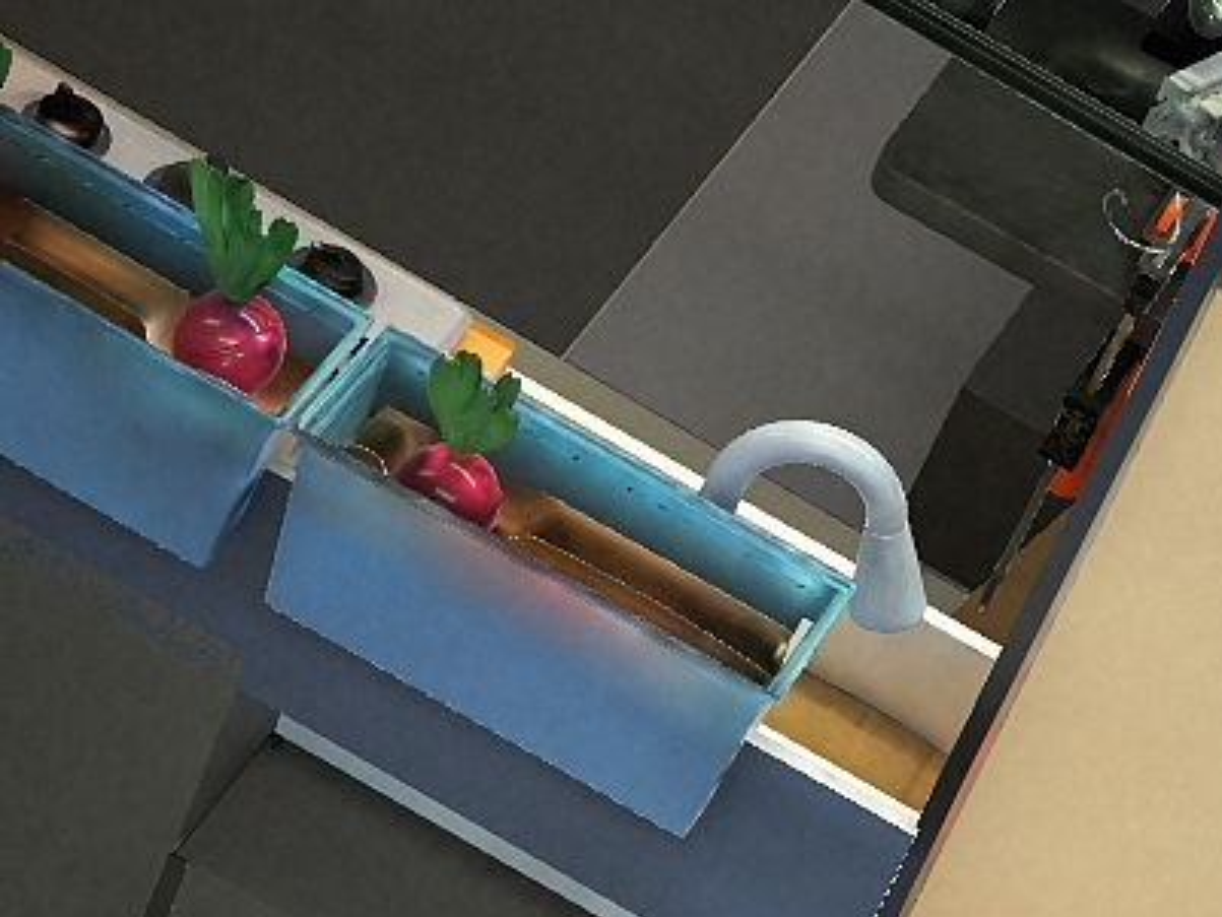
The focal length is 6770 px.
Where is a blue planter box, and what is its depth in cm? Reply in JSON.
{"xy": [629, 577], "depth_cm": 322.4}
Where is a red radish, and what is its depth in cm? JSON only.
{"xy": [452, 391], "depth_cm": 316.1}
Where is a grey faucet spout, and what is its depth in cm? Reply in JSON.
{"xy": [882, 592], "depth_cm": 327.1}
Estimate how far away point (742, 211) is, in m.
4.58
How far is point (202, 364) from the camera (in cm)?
320.6
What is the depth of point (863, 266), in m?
4.58
